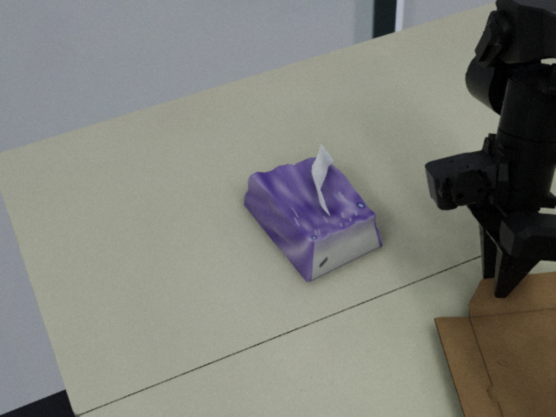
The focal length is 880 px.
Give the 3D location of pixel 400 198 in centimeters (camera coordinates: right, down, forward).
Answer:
(13.4, -1.1, 96.1)

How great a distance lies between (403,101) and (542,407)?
445 mm

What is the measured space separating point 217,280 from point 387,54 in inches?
16.84

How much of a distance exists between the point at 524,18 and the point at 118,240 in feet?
1.550

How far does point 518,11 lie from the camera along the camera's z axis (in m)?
0.708

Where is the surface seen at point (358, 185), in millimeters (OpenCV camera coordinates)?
(90, -26, 978)

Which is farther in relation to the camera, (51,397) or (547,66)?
(51,397)

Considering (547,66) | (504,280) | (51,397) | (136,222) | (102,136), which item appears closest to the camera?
(547,66)

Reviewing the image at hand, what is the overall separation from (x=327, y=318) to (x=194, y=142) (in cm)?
30.4

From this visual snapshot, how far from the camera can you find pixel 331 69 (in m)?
1.131

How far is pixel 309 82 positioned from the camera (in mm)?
1112

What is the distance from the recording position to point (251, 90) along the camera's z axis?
1.106m

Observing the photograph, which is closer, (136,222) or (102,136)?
(136,222)

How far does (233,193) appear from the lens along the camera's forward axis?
0.978 metres

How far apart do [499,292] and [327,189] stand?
0.207 metres

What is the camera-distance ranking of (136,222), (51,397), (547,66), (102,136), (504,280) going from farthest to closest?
1. (51,397)
2. (102,136)
3. (136,222)
4. (504,280)
5. (547,66)

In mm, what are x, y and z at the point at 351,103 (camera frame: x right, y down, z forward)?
(90, -129, 1079)

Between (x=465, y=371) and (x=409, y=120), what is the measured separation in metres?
0.368

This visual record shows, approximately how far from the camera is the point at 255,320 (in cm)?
85.4

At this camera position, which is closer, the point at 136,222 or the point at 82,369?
the point at 82,369

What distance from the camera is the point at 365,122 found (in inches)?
41.46

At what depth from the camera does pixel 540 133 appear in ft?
2.476

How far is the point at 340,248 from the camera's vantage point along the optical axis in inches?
34.65
